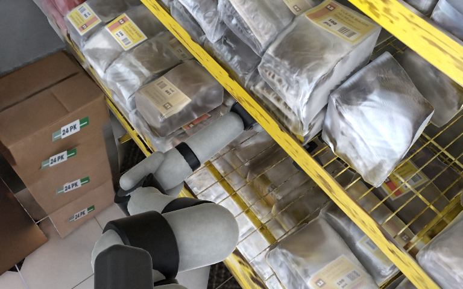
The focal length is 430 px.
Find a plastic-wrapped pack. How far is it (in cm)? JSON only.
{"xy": [187, 99], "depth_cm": 92.2}
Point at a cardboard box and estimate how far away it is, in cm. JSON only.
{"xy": [64, 165], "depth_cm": 152.4}
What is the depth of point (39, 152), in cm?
138.2
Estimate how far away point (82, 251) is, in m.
1.775
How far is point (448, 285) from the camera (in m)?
0.562
